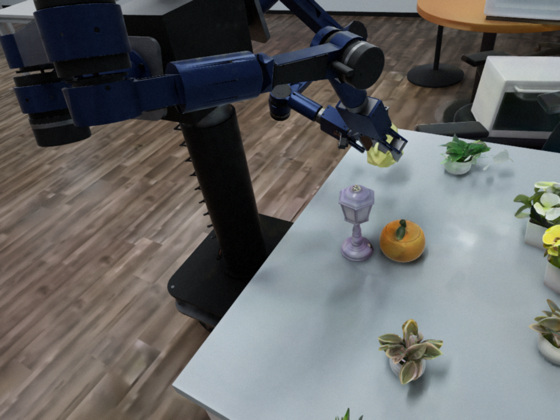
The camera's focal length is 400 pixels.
**Question:** Measure how much further back the green leafy plant at pixel (456, 152) is relative to the orange jar at pixel (416, 248). Reply in plain English.
**Answer:** The green leafy plant at pixel (456, 152) is 192 millimeters farther back.

**Question:** I'd like to know the distance between the purple lantern lamp at pixel (354, 205) and the green leafy plant at pixel (456, 152). Reply in plain English.
**Answer:** Looks like 424 millimeters.

**Question:** depth from camera for the succulent at pixel (407, 349)
Reply in plain English.
**Answer:** Approximately 675 millimeters.

**Question:** So how far away from us is the purple lantern lamp at pixel (354, 205) in this picture? Reply in plain English.
**Answer:** Somewhere near 820 millimeters.

**Question:** How far does the succulent at pixel (407, 349) sit from the spot at (239, 278)? Reply in plain English.
**Answer:** 826 millimeters or so.

**Question:** Let me know the depth of the spot at (108, 99). Reply in plain English.
**Answer:** 408 millimeters from the camera.

